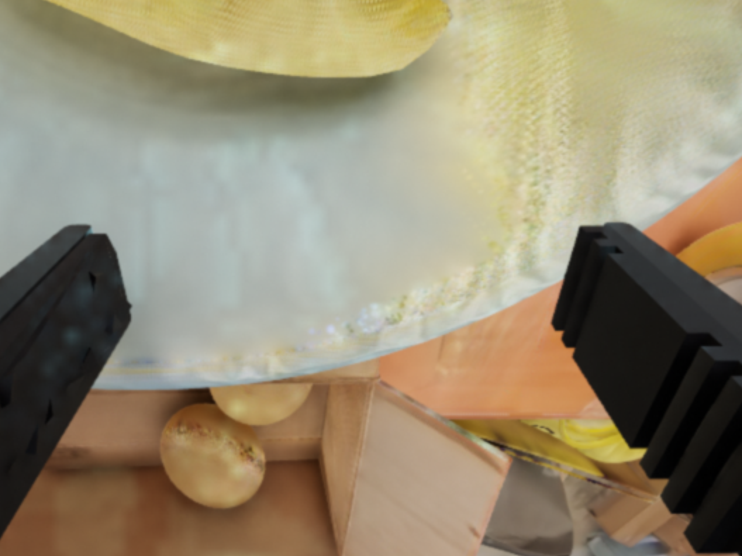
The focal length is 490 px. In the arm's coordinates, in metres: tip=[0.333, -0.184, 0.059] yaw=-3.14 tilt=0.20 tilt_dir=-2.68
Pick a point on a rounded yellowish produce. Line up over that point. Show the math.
Rounded yellowish produce: at (211, 455)
Going straight down, the gripper lands at: (280, 135)
Error right in the picture ≈ -0.042 m
Error up in the picture ≈ -0.143 m
Picture right, in the arm's axes = (cos(yaw), sin(yaw)) = (cos(-3.14), sin(-3.14)) = (-1.000, -0.002)
Picture up, in the arm's axes = (-sin(yaw), cos(yaw)) = (0.002, -1.000)
Move = error right × picture right + error up × picture up = -0.042 × (-1.000, -0.002) + (-0.143) × (0.002, -1.000) = (0.042, 0.143) m
New position = tip + move = (0.333, -0.184) + (0.042, 0.143) = (0.375, -0.041) m
Length of the move = √(0.042² + 0.143²) = 0.149 m
Lined up already (within 0.02 m)? 0.149 ≥ 0.02, so no
